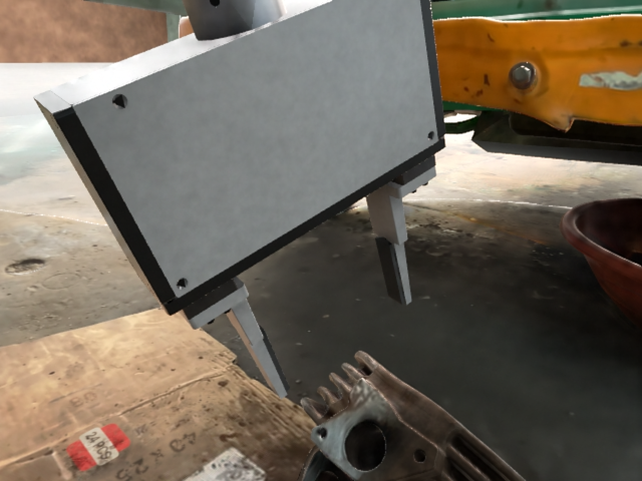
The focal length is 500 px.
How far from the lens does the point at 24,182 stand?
5.079 ft

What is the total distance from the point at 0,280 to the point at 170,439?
1.731ft

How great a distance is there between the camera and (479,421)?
540mm

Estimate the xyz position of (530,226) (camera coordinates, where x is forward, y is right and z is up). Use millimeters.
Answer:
(1136, 474, 31)

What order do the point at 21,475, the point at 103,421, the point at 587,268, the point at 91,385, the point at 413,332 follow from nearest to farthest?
1. the point at 21,475
2. the point at 103,421
3. the point at 91,385
4. the point at 413,332
5. the point at 587,268

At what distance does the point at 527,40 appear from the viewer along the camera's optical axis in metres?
0.483

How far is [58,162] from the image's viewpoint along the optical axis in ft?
5.996

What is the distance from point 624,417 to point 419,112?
1.646ft

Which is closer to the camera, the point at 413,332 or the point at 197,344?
the point at 197,344

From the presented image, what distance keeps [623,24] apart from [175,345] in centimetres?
59.7

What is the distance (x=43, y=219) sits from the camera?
1078 millimetres

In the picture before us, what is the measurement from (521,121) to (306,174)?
54.7 centimetres

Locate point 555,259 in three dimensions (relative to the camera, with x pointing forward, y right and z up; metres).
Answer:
(0.963, 0.450, -0.036)

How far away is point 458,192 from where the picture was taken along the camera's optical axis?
165.4 centimetres

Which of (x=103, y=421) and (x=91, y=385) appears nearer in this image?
(x=103, y=421)

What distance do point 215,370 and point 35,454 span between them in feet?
0.639

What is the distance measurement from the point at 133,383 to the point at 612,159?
822 millimetres

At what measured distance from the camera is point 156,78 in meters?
0.158

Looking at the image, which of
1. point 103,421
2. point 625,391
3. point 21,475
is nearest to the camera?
point 21,475

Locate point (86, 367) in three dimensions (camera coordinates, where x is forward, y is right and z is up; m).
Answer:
(0.576, -0.269, -0.146)

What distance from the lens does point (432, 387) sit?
0.592 metres

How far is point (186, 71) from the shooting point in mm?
162

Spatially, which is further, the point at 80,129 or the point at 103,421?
the point at 103,421
